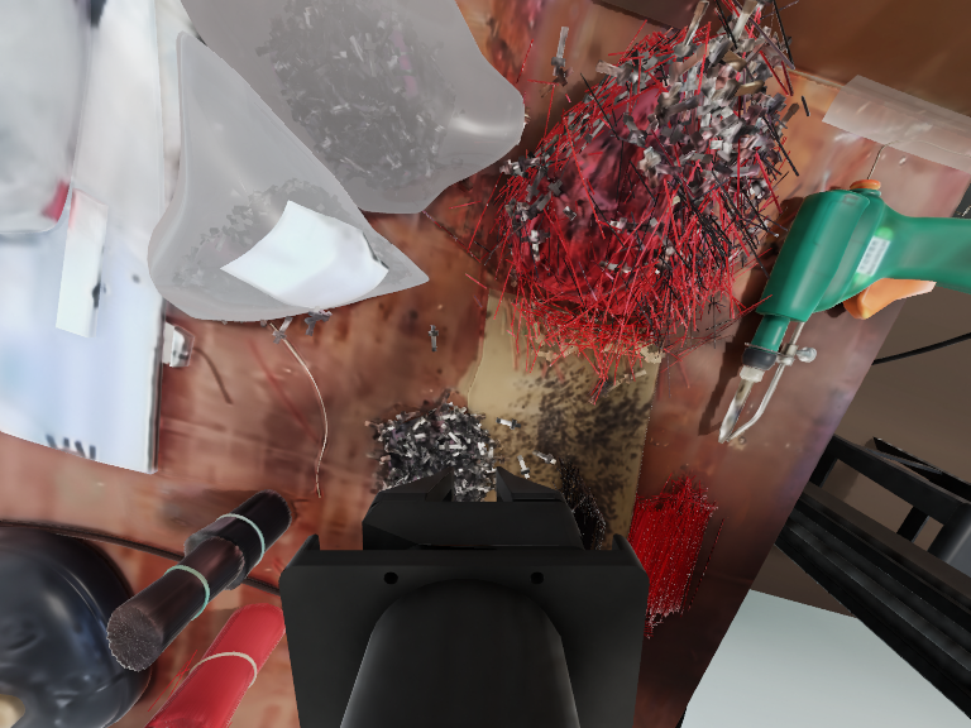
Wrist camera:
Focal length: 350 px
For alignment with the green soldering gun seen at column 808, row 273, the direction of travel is right.
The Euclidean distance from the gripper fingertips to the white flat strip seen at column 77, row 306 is thirty-one centimetres.
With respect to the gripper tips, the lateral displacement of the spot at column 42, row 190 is twenty-eight centimetres to the left.
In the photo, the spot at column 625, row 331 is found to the right of the gripper.
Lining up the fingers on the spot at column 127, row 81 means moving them twenty-three centimetres to the left and twenty-four centimetres up.
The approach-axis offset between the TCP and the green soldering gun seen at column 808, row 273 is six centimetres.
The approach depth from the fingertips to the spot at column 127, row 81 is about eight centimetres.
